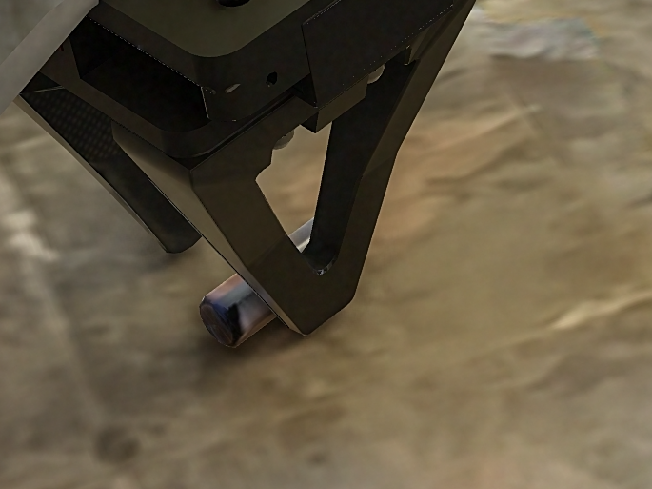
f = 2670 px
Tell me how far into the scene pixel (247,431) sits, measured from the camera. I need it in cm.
Around 47.9 cm.
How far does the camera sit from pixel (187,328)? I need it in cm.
Around 50.3 cm.
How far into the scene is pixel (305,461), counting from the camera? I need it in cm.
Around 47.0 cm.
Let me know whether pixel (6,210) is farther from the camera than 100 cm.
No.
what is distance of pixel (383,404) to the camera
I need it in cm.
Around 47.9 cm.
